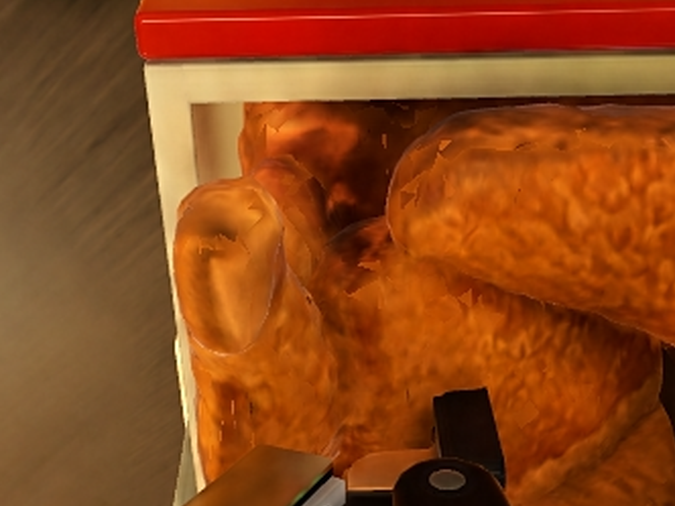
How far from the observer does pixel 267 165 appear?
0.514ft

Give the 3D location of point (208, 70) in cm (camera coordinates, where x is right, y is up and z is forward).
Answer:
(-1.7, 2.3, 14.9)

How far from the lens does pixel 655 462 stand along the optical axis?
0.156m

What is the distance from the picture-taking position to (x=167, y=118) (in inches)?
5.99

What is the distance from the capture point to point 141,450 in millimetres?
312

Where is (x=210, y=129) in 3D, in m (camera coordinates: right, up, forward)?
(-0.019, 0.018, 0.173)

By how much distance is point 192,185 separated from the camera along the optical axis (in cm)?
15.7

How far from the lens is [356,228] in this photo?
0.507 ft

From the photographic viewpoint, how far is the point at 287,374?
0.138 m

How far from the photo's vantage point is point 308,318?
14.1cm

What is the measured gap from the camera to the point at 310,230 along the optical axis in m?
0.154
